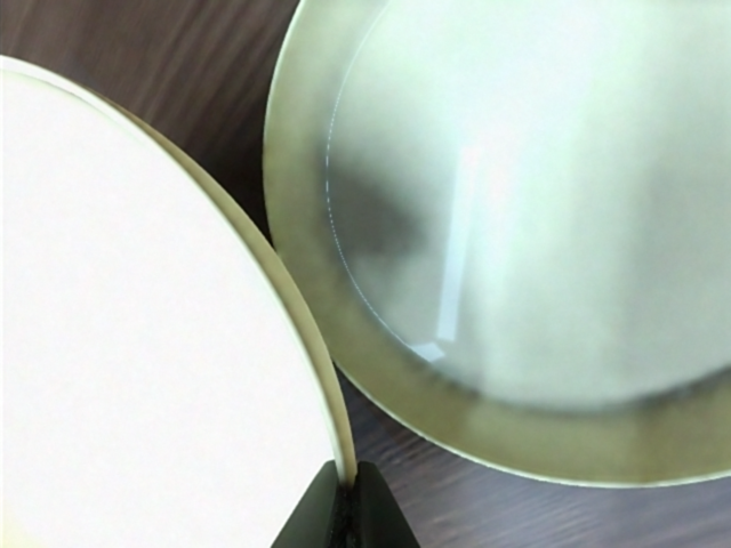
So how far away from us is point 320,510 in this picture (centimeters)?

6.5

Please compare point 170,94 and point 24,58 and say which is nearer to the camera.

point 170,94

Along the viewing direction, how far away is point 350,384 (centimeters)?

19.7

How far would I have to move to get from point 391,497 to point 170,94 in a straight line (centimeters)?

20.2

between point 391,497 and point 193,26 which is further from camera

point 193,26

